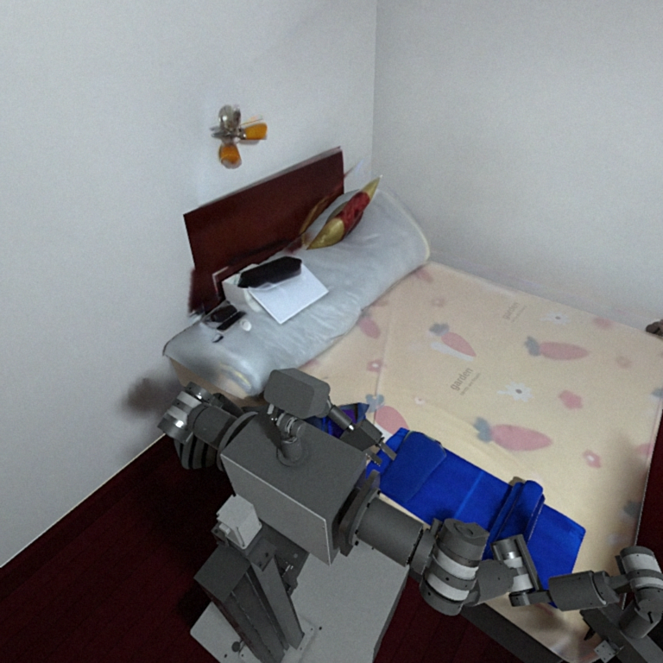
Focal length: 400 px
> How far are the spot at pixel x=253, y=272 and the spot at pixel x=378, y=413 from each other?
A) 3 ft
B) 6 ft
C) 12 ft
A
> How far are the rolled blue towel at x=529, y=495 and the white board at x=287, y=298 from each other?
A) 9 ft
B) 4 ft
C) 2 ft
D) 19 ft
B
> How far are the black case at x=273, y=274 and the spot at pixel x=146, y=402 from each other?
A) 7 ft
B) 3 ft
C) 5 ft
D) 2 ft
B
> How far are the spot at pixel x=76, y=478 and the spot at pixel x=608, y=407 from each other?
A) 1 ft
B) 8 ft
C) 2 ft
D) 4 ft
B
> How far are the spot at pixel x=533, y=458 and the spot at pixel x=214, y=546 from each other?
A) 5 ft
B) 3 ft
A
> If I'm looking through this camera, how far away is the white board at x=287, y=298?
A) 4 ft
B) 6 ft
B
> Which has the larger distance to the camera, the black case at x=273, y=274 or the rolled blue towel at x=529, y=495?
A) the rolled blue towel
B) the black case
B
